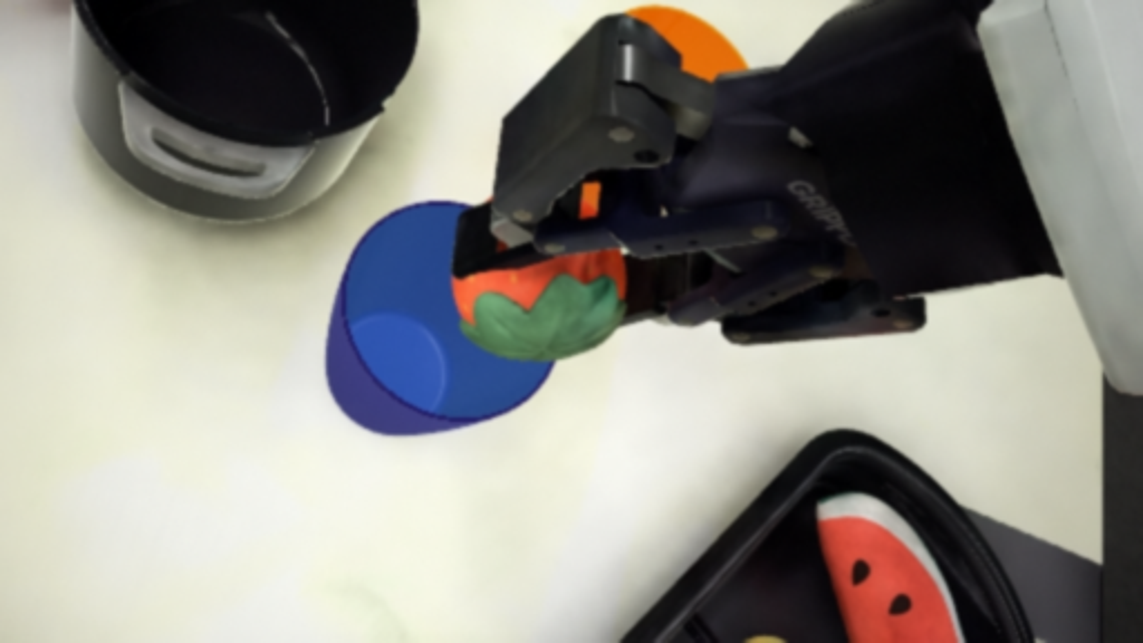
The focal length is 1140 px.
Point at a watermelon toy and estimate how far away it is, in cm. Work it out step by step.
Pixel: (856, 536)
Opposite edges: (833, 588), (932, 558)
Apparent span = sqrt((932 - 833)**2 + (588 - 558)**2) = 103 px
Real span ~ 4.2 cm
Distance = focal length * real span / apparent span = 1140 * 4.2 / 103 = 46.5 cm
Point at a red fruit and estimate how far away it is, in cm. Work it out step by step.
Pixel: (548, 306)
Opposite edges: (460, 327), (624, 294)
Apparent span = sqrt((624 - 460)**2 + (327 - 294)**2) = 167 px
Real span ~ 4.9 cm
Distance = focal length * real span / apparent span = 1140 * 4.9 / 167 = 33.4 cm
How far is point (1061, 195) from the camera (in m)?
0.162
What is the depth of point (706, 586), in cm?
44.4
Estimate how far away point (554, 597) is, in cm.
44.7
